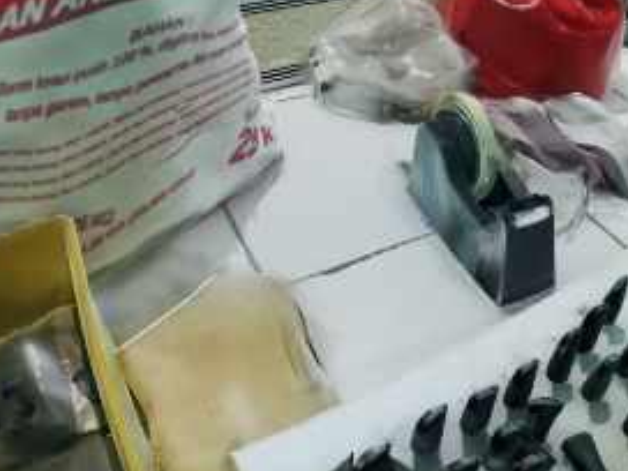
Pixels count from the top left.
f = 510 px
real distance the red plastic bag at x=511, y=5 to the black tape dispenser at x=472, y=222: 37 cm
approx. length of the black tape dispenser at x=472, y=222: 18 cm
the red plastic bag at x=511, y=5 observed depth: 59 cm
